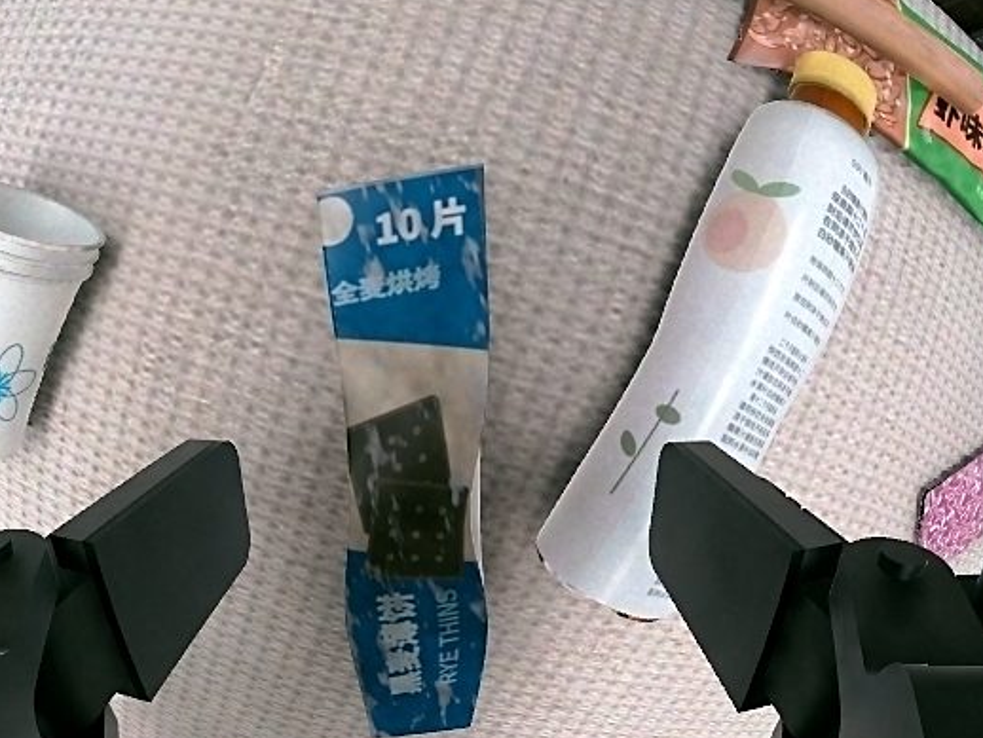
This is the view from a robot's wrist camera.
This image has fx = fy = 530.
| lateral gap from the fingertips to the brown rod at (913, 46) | 19.6 cm to the right |
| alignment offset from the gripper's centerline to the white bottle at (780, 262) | 9.7 cm to the right, 4.1 cm up |
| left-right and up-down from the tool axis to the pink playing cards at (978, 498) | 32.6 cm to the right, 8.4 cm down |
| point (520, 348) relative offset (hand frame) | 2.4 cm to the right, 0.6 cm up, 11.9 cm forward |
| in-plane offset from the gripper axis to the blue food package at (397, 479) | 1.7 cm to the left, 2.5 cm down |
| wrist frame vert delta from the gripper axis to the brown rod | 14.6 cm up |
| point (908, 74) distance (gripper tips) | 27.7 cm |
